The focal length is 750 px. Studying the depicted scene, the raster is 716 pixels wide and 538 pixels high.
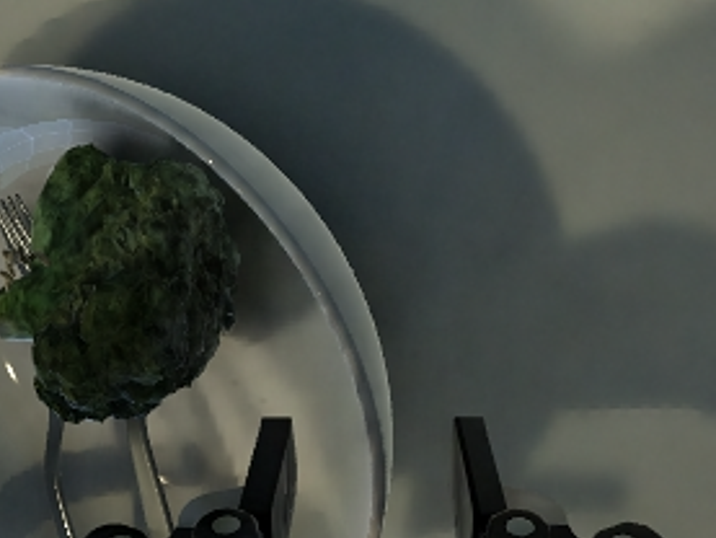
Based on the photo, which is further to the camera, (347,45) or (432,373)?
(432,373)

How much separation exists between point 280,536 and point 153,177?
0.081 metres

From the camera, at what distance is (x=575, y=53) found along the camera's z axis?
0.164m

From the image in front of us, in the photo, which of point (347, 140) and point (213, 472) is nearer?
point (347, 140)

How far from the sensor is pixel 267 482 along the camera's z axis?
0.144 meters

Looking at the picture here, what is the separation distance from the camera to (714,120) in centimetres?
15.8

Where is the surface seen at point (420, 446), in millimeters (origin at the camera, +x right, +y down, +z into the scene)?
(18, 51, 214)

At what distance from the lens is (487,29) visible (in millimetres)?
169

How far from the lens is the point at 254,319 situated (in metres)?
0.207

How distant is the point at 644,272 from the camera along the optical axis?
17.5 cm

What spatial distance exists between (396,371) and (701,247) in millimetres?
89

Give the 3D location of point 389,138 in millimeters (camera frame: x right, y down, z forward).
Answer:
(8, -33, 186)

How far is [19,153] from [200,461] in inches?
4.38

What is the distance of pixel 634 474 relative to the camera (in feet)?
0.635

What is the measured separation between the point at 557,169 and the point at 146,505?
14.2 centimetres

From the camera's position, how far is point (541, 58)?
16.7cm
